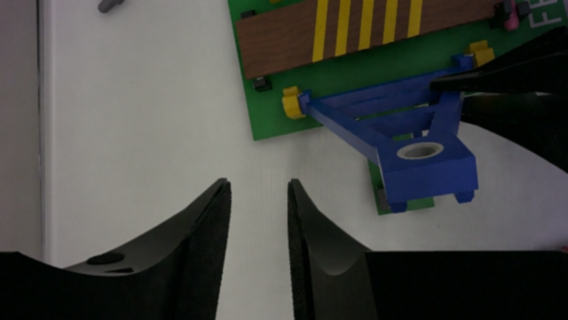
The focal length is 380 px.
how far left-right is the surface at [240, 40] relative to the hand
1: 1.1in left
2: 1.1in right
1
Still short of the surface at [100, 130] after the jaws advance 20in straight ahead?
1: No
2: Yes
1
how far do the fingers have to go forward to get to the surface at [521, 142]
1: 0.8in
2: 0.5in
3: 1.9in
4: 1.2in
3
Can you confirm the jaws are lined up with the surface at [521, 142] to within 2in?
1: Yes
2: No
2
